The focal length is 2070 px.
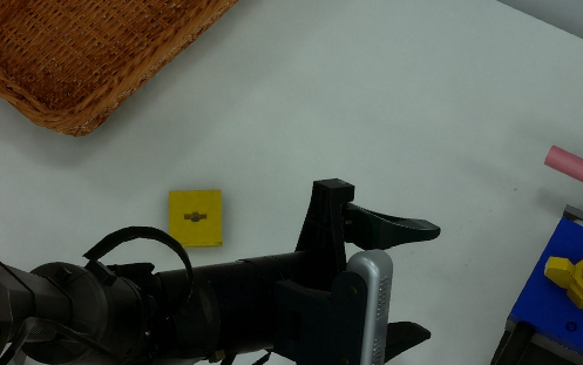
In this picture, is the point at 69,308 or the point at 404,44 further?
the point at 404,44

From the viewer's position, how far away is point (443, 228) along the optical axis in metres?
1.66

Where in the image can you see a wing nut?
(558,270)

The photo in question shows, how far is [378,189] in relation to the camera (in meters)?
1.68

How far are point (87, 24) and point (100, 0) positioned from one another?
0.03m

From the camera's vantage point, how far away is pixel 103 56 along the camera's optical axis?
1723mm

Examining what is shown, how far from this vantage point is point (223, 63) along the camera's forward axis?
173.5cm

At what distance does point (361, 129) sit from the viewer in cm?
170.5

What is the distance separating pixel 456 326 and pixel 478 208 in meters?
0.11

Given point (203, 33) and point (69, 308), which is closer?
point (69, 308)

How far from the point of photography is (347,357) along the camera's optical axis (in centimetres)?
123.3

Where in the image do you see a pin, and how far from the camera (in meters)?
(555, 161), 1.579 meters

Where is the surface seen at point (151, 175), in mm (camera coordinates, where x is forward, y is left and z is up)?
(1687, 113, 6)

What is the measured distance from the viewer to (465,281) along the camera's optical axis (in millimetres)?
1641

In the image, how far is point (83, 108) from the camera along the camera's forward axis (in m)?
1.61

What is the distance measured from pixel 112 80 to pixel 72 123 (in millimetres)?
49

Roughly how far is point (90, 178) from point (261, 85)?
0.16m

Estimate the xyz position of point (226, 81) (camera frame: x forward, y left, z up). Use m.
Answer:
(1.727, 0.054, 0.084)

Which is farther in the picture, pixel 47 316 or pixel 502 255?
pixel 502 255
